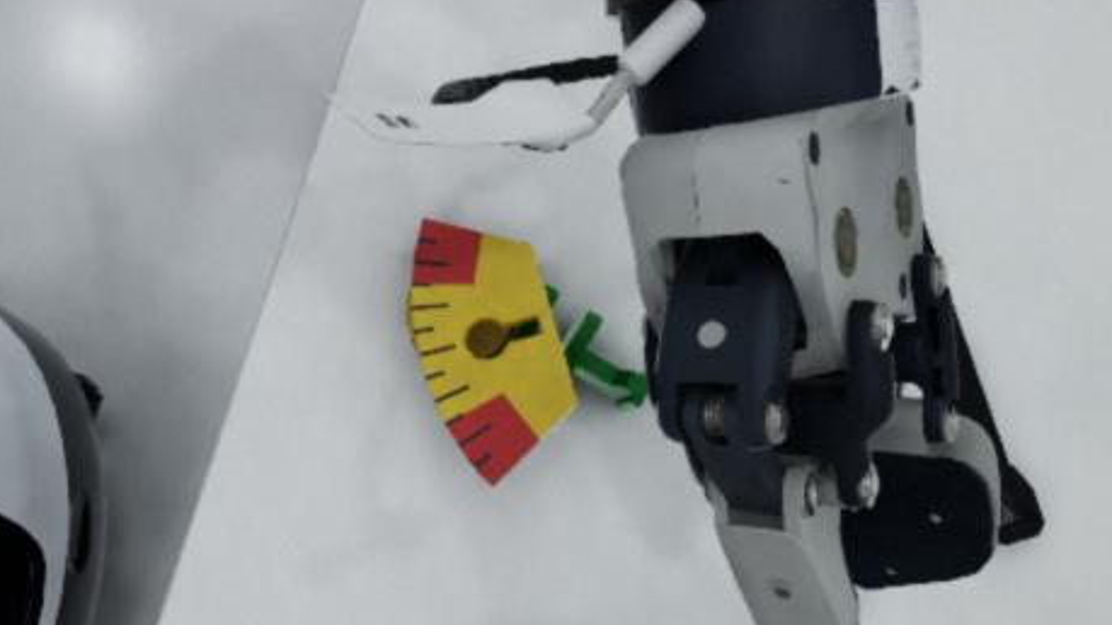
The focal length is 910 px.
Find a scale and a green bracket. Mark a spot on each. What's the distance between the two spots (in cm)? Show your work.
Scale: pixel (497, 272), depth ≈ 31.8 cm
Green bracket: pixel (580, 362), depth ≈ 32.6 cm
Gap across the image ≈ 4.4 cm
Depth gap = 32.6 - 31.8 = 0.8 cm
Total distance = √(gap across the image² + depth gap²) = √(4.4² + 0.8²) = 4.5 cm
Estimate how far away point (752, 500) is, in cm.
17.9
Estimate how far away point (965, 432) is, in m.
0.212
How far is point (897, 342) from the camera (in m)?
0.205
